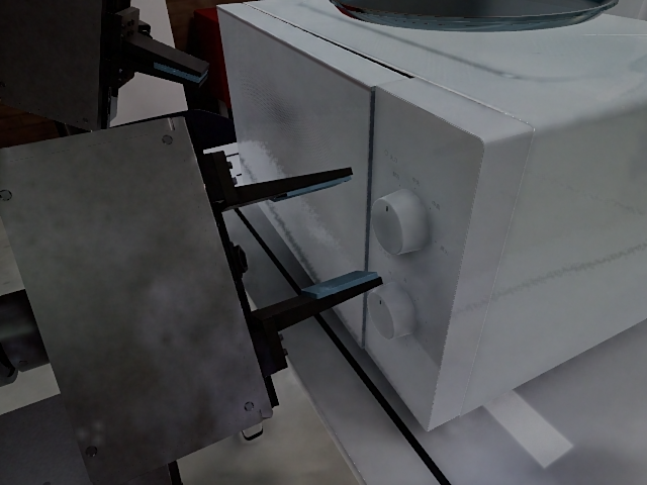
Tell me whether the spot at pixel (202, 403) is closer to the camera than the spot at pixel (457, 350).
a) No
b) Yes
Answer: b
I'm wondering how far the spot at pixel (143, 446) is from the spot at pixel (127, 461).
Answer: 0.8 cm
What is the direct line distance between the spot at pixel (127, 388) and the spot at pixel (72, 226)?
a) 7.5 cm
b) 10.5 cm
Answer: a
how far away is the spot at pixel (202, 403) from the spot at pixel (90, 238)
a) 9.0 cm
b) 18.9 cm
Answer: a
